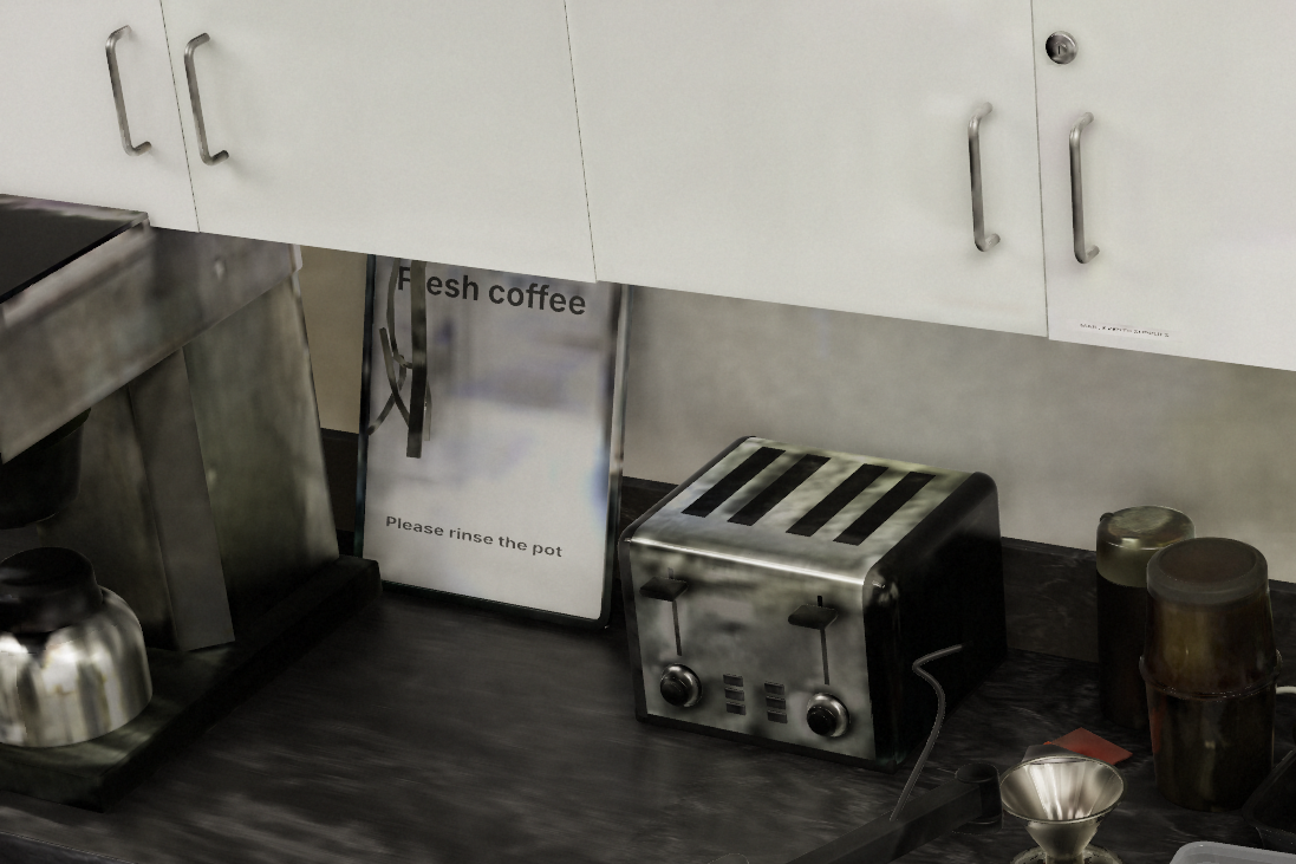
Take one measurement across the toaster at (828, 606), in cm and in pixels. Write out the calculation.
Actual size: about 35.3 cm
Opposite edges: (620, 573), (1006, 634)
Size in the image = sqrt((1006 - 620)^2 + (634 - 573)^2) = 391 px
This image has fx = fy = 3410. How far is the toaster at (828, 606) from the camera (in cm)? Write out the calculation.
Depth = focal length * actual size / size in the image = 3410 * 35.3 / 391 = 307.9 cm
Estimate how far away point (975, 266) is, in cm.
255.3
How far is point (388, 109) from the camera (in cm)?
275.9
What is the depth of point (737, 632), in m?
2.913
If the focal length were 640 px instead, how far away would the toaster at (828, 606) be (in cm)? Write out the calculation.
Depth = focal length * actual size / size in the image = 640 * 35.3 / 391 = 57.8 cm
